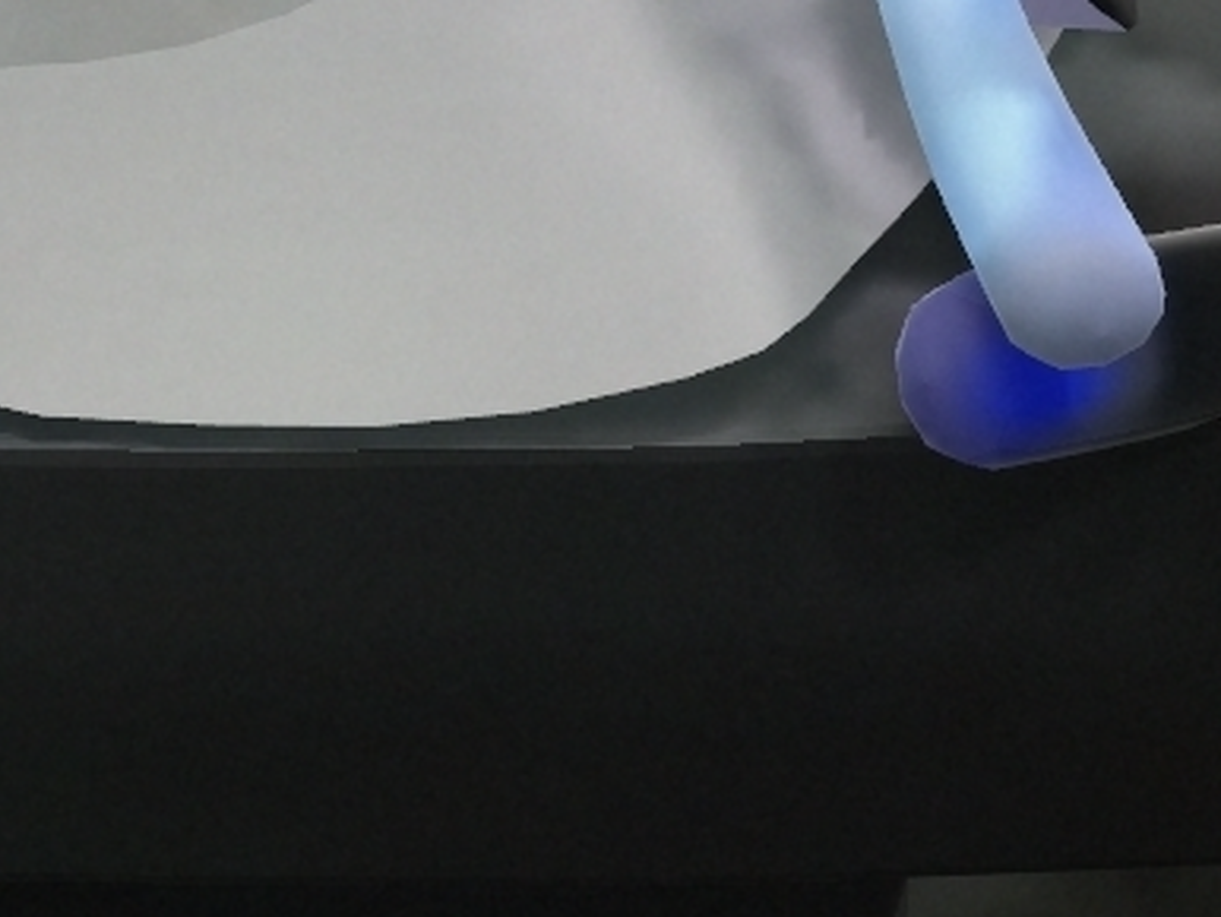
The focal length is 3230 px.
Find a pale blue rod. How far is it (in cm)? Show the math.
Position in the image: (1010, 102)
Endpoints: (945, 207), (1088, 135)
Span in the image = √((1088 − 945)² + (207 − 135)²) = 160 px
Physical span ≈ 1.9 cm
Depth = focal length × physical span / span in the image = 3230 × 1.9 / 160 = 38.4 cm
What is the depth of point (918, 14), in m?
0.400
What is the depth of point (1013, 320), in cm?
37.1
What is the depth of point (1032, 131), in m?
0.382
